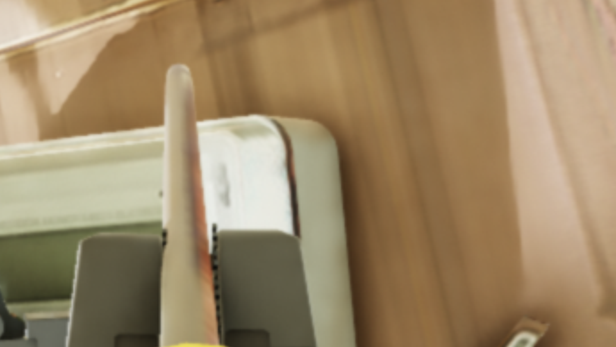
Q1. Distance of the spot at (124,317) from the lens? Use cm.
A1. 12.3 cm

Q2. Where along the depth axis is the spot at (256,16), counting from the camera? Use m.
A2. 0.369 m

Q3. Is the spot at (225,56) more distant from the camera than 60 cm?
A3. No

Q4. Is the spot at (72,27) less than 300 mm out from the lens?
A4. No

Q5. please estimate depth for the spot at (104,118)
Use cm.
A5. 38.7 cm

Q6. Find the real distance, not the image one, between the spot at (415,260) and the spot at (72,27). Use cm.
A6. 11.8 cm

